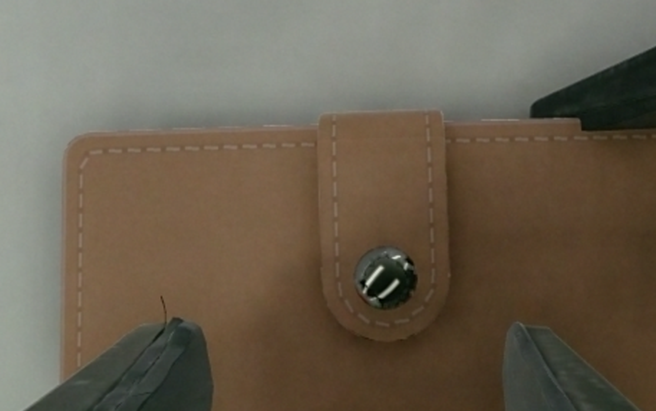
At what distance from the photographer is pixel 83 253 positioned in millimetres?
188

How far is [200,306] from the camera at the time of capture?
0.19 meters

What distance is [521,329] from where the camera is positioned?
139 mm

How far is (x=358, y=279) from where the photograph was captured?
181 millimetres

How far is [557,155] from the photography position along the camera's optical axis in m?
0.18

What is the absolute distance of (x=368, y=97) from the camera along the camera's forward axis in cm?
21.3

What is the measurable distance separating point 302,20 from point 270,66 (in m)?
0.01

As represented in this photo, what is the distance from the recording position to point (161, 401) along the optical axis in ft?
0.41

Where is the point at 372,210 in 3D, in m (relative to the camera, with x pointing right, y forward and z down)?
(0.007, 0.182, 0.001)

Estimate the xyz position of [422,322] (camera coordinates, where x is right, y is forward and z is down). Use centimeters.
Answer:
(1.5, 18.2, 1.8)

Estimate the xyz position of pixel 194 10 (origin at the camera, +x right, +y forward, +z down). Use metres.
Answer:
(-0.025, 0.216, -0.037)

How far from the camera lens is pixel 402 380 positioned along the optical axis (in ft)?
0.60

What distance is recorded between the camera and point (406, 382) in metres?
0.18
